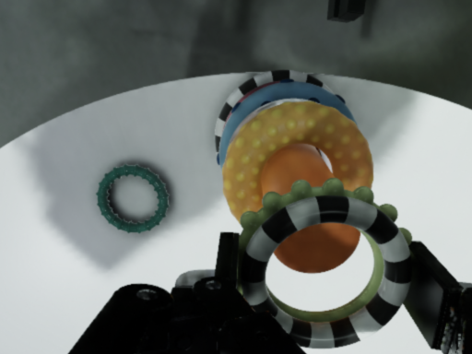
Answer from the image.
Q1. Lateral offset, tool tip to the dark green ring at (128, 171)?
A) right: 12.4 cm
B) left: 12.4 cm
A1. B

Q2. How far are the fingers' ends from the yellow ring at (308, 130)?
A) 8.7 cm
B) 17.2 cm
A2. A

Q3. How much farther forward along the tool axis is the dark green ring at (128, 171) than the fingertips?
A) 30.2 cm
B) 18.9 cm
C) 48.2 cm
D) 77.1 cm
A3. B

